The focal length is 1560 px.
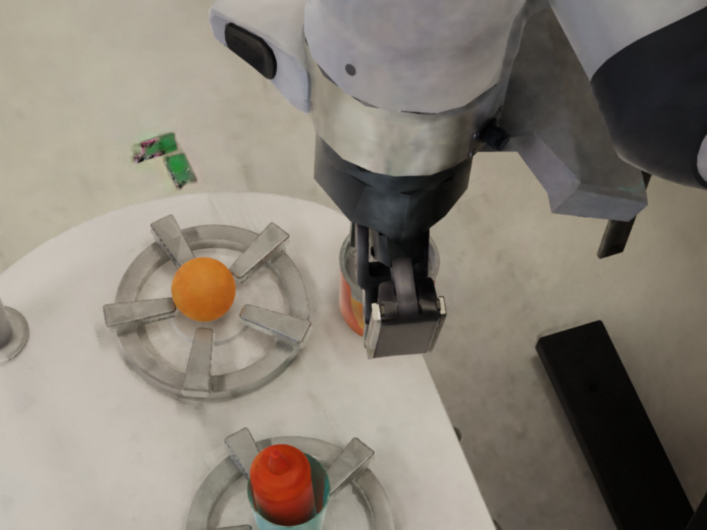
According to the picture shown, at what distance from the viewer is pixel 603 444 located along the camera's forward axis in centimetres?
147.0

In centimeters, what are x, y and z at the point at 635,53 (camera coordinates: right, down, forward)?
(9.8, -7.4, 54.2)

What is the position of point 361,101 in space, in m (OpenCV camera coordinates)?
(0.003, -0.065, 0.619)

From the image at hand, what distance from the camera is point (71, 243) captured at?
42.70 inches

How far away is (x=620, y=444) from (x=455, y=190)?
2.699 feet

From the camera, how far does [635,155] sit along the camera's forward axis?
566 millimetres

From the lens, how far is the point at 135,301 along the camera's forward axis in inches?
40.66

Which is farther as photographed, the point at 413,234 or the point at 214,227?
the point at 214,227

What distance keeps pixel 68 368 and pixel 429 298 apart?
0.395 meters

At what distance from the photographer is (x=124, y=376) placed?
3.388ft

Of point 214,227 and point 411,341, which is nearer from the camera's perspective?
point 411,341

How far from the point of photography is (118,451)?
3.297 ft

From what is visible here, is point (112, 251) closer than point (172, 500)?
No

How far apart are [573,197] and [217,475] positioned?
40.7 cm

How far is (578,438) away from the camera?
148.6 cm

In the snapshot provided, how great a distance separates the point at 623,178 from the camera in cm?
66.3
